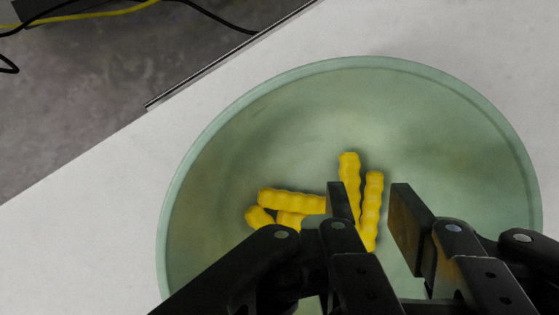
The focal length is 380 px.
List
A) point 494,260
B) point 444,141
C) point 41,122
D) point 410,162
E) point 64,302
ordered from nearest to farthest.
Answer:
1. point 494,260
2. point 444,141
3. point 410,162
4. point 64,302
5. point 41,122

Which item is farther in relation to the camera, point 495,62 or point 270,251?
point 495,62

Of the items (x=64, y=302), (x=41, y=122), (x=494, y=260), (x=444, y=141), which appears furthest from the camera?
(x=41, y=122)

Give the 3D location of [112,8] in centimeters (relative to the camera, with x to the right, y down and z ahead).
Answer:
(-44.4, -39.6, 101.4)

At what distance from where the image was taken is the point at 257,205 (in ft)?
0.735

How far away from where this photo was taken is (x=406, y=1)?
0.224 m

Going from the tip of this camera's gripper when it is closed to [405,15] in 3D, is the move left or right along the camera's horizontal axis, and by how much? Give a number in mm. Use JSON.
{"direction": "right", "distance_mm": 37}

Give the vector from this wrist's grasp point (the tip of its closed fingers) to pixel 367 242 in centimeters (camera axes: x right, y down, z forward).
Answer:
(1.6, 3.2, 6.5)

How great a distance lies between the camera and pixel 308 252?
117 mm

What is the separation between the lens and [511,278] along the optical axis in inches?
3.53

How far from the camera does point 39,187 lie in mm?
229

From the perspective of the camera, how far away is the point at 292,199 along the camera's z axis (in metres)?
0.226

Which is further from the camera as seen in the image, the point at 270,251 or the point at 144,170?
the point at 144,170

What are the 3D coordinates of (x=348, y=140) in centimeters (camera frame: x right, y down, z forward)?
(4.1, -1.0, 22.9)

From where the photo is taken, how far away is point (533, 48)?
23.7 cm

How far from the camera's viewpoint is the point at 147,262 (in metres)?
0.246

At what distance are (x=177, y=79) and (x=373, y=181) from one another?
0.940 metres

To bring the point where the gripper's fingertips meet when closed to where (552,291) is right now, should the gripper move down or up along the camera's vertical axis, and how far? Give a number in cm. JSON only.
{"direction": "down", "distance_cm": 1.9}

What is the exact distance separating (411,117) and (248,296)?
0.132 m

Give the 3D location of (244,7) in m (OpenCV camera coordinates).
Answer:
(-0.097, -0.409, 1.043)

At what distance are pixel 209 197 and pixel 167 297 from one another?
53mm

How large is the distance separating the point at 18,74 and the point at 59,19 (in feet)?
1.636

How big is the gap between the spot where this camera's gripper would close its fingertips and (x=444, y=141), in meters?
0.058

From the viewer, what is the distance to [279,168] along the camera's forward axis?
9.14 inches

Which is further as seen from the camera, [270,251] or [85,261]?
[85,261]

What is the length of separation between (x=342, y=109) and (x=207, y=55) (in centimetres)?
92.2
